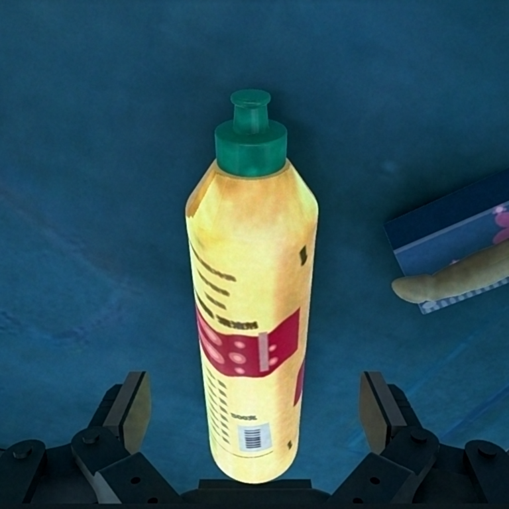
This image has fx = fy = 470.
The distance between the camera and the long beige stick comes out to 22.1 cm.
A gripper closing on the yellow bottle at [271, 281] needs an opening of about 5.4 cm.
